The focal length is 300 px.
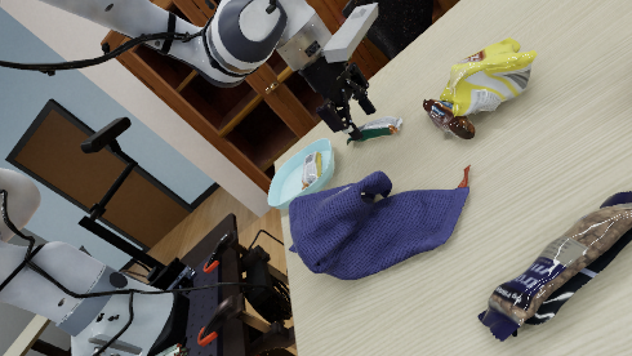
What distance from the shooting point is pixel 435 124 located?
1.667 feet

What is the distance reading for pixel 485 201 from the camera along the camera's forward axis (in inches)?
14.27

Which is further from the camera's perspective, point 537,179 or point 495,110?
point 495,110

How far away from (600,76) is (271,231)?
1939mm

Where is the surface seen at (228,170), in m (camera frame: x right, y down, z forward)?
(-0.670, -0.048, 2.174)

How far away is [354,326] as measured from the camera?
35.0cm

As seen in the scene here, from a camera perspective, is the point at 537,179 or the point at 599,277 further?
the point at 537,179

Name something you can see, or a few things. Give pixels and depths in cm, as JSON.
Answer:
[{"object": "yellow snack bag", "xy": [497, 63], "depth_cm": 40.5}, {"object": "white snack bar", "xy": [368, 130], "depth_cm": 61.2}, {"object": "purple-blue cloth", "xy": [320, 223], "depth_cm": 37.9}, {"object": "brown snack packet", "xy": [463, 132], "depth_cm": 44.2}]

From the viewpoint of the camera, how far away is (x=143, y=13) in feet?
1.41

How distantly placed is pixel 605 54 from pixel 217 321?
0.62 metres

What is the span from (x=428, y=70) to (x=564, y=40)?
0.24 m

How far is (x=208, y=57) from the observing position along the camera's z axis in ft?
1.51

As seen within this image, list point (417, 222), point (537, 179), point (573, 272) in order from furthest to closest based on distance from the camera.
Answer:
point (417, 222), point (537, 179), point (573, 272)

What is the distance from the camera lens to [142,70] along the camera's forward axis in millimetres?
1351

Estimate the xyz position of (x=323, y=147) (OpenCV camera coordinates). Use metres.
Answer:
(0.011, -0.071, 0.728)

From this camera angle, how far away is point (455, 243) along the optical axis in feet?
1.14

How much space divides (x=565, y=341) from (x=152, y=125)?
2.19 m

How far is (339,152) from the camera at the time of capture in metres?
0.68
